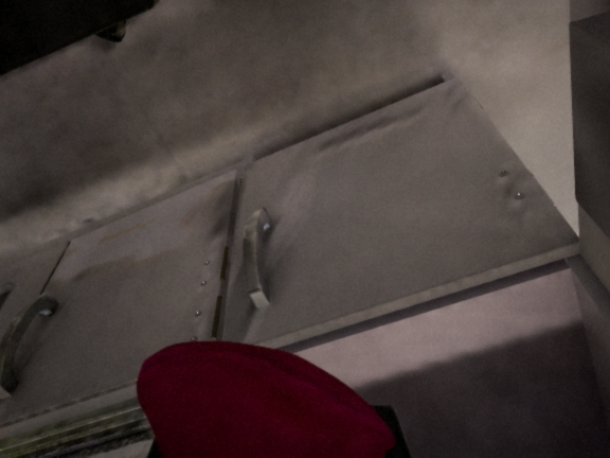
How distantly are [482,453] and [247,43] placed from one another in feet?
1.52

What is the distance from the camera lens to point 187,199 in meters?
0.66

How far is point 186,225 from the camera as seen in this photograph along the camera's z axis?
610 millimetres

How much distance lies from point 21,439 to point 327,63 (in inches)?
18.58

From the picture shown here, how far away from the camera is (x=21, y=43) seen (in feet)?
1.80

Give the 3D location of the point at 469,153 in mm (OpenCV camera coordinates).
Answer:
(137, -63, 495)

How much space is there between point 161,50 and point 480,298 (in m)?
0.44

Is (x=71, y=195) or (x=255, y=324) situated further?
(x=71, y=195)

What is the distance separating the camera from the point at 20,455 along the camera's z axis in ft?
1.37

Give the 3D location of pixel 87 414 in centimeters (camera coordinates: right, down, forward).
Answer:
(-16.0, 13.6, 42.4)

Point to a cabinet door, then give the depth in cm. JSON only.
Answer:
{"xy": [316, 244], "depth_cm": 48.1}

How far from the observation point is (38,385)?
48.5 cm

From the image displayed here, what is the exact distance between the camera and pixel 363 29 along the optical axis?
63.3 cm

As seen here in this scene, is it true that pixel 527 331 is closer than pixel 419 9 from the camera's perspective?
Yes

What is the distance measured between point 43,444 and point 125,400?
66 mm

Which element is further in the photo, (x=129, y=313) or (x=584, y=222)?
(x=129, y=313)

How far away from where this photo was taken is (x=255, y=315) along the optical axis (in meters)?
0.44

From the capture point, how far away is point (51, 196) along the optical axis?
2.412ft
